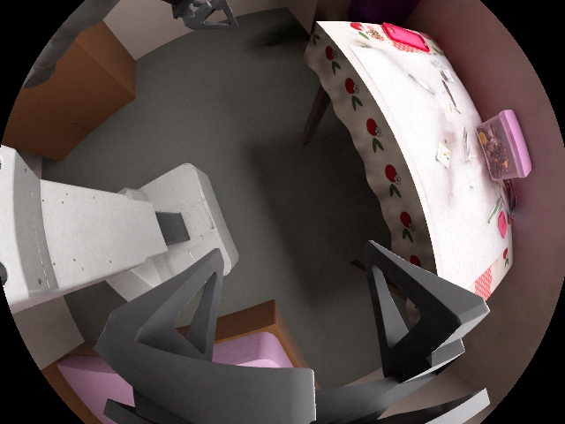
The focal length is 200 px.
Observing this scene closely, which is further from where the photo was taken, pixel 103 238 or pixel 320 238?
pixel 320 238

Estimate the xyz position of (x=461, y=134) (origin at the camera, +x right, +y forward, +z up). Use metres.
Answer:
(0.446, 0.329, 0.193)

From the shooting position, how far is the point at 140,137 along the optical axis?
1.001 metres

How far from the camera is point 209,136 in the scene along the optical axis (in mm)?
1025

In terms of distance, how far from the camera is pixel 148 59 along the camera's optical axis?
3.341 ft

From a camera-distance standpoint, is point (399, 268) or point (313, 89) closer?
point (399, 268)

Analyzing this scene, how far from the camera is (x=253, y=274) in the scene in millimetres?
1013

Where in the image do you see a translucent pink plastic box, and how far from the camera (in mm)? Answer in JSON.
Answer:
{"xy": [498, 162], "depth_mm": 289}

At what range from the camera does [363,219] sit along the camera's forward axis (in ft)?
3.454

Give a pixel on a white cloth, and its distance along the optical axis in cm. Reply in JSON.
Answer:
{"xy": [403, 96], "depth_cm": 32.2}

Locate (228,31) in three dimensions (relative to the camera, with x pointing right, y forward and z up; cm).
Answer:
(-42.1, 105.7, 140.0)

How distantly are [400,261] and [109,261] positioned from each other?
1.459 ft

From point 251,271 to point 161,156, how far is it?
846 mm

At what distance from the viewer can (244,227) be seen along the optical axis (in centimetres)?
101.9

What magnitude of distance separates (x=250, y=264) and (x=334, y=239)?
0.465 meters

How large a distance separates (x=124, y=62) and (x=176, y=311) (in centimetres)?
175.7

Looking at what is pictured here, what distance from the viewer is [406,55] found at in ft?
1.072

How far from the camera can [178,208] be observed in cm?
75.6
